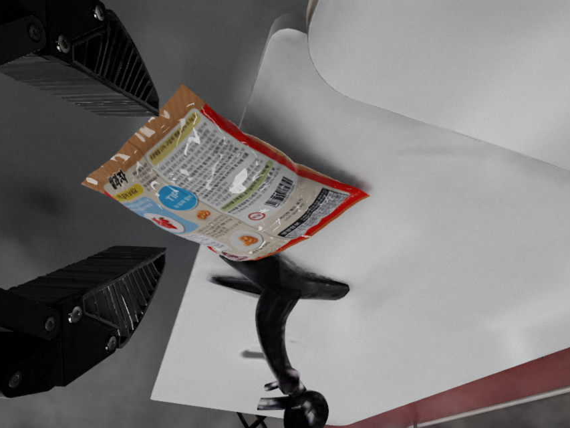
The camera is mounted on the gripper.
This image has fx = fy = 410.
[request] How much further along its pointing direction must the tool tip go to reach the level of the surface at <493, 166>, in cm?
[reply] About 18.1cm
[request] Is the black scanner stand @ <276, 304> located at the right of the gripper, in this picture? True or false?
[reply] True
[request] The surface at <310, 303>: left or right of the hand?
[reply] Right
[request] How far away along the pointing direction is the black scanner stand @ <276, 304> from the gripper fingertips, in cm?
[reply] About 29.1cm
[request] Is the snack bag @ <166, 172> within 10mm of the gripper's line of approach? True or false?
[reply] False
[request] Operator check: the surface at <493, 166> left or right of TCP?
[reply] Right
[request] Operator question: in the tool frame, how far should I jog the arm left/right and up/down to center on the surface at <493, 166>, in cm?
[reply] Right: 22.0cm / up: 1.4cm
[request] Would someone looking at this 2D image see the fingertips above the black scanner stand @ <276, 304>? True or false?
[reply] True
